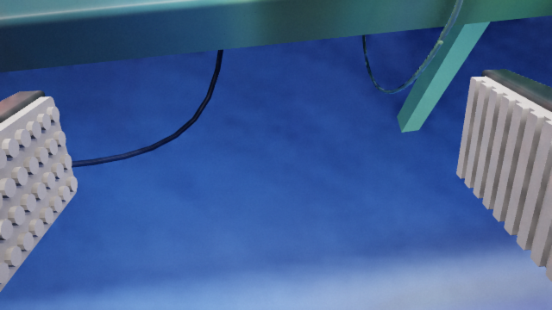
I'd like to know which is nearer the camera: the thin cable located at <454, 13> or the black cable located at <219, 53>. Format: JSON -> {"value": "thin cable"}
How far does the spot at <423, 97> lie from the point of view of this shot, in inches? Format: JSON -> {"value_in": 36.0}
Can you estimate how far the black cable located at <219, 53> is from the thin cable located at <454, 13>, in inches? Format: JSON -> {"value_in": 7.4}
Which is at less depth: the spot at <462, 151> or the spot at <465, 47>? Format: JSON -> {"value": "spot at <462, 151>"}
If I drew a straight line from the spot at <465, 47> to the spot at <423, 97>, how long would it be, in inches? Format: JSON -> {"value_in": 6.5}
